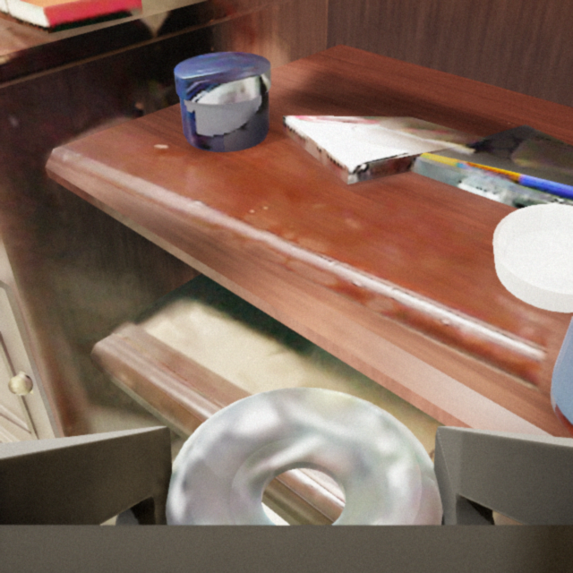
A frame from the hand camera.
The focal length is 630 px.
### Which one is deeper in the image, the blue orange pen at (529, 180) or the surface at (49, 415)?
the surface at (49, 415)

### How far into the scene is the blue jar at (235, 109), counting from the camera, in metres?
about 0.488 m

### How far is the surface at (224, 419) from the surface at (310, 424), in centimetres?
about 1.7 cm

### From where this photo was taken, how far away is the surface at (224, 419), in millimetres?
about 119 mm

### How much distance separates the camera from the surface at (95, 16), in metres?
about 0.516 m

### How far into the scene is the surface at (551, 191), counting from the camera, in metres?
about 0.428 m

